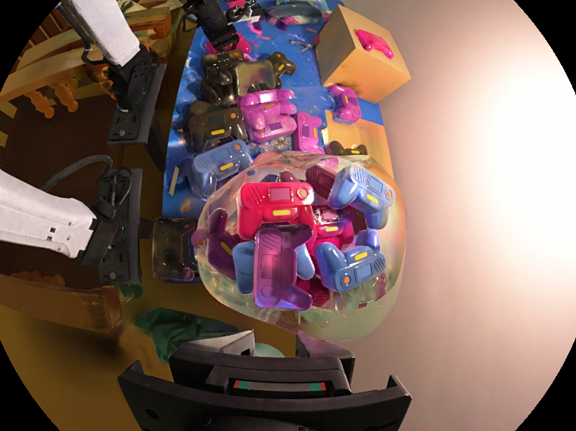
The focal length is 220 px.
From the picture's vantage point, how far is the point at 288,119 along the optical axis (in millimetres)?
457

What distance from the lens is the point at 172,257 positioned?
0.35 meters

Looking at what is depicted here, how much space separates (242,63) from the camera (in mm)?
352

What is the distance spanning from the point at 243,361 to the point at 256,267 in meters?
0.23

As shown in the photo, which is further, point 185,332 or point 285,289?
point 185,332

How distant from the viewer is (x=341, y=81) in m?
0.52

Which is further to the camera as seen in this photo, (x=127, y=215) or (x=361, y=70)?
(x=361, y=70)

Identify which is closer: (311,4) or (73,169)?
(73,169)

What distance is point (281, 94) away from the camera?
16.42 inches

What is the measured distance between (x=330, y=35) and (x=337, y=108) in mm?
242

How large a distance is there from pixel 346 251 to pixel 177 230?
29.5 cm

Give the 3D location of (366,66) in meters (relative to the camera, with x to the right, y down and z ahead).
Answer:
(0.206, -0.392, 0.445)

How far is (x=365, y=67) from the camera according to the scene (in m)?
0.45

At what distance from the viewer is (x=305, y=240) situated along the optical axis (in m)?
0.30

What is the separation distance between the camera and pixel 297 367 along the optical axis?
64mm

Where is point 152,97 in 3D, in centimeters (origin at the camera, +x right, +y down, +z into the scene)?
(-29.9, -26.0, 36.1)

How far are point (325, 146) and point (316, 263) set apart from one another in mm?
306

